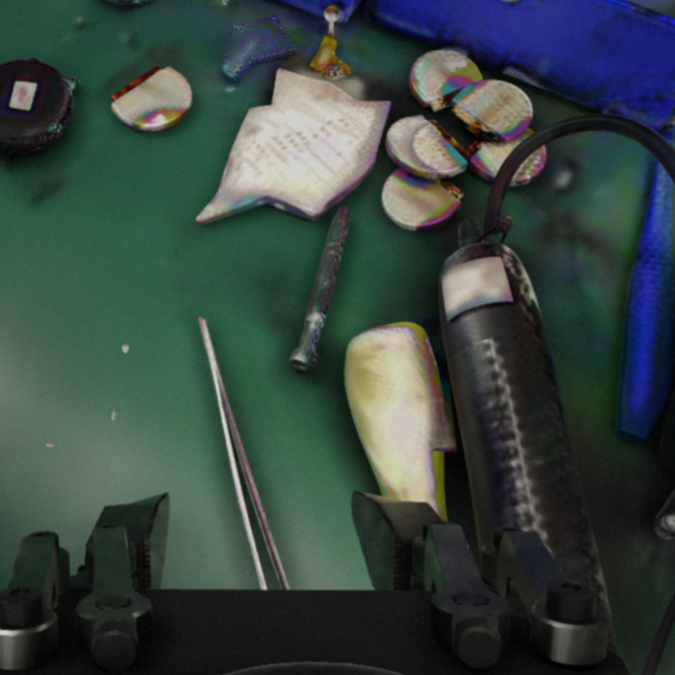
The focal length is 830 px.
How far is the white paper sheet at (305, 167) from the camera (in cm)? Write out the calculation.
Physical size ≈ 5.6 cm
Edge pixels: (237, 135), (352, 190)
Size in the image = √((352 − 237)² + (190 − 135)²) = 127 px
Depth = focal length × physical size / size in the image = 830 × 5.6 / 127 = 36.6 cm
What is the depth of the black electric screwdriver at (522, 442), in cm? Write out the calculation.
Physical size ≈ 3.4 cm
Edge pixels: (464, 455), (568, 432)
Size in the image = √((568 − 464)² + (455 − 432)²) = 107 px
Depth = focal length × physical size / size in the image = 830 × 3.4 / 107 = 26.4 cm
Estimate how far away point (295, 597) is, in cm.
13.9
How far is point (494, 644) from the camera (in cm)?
11.2
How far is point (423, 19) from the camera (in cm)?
37.4
